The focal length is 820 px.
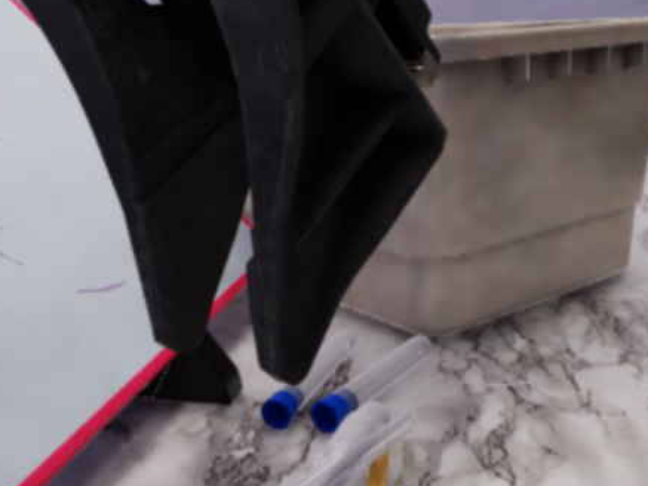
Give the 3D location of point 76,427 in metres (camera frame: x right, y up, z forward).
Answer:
(-0.083, -0.062, 0.274)

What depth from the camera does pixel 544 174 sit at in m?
0.411

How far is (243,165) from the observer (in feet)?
0.812

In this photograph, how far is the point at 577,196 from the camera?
43.2 centimetres

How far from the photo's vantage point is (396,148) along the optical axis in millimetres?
227

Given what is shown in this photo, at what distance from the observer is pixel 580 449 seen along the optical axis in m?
0.302

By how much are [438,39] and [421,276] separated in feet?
0.371

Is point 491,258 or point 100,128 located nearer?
point 100,128

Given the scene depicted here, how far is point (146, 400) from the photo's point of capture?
0.358 meters

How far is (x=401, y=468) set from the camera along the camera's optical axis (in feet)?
0.968

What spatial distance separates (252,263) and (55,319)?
0.457 feet

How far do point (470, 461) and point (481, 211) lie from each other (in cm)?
13.2

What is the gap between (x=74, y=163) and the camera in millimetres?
395

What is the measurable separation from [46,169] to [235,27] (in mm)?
230

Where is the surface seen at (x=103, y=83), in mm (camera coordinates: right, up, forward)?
(-55, 40, 204)

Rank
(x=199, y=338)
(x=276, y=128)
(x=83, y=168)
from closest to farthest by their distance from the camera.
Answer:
1. (x=276, y=128)
2. (x=199, y=338)
3. (x=83, y=168)

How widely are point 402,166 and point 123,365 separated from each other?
0.150m

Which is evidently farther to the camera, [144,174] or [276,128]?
[144,174]

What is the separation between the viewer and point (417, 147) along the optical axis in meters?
0.224

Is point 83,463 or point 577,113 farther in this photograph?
point 577,113

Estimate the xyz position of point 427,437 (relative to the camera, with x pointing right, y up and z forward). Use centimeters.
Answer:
(4.0, -7.4, 31.6)

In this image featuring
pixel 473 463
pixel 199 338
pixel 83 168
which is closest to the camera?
pixel 199 338

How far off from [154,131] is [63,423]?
113mm
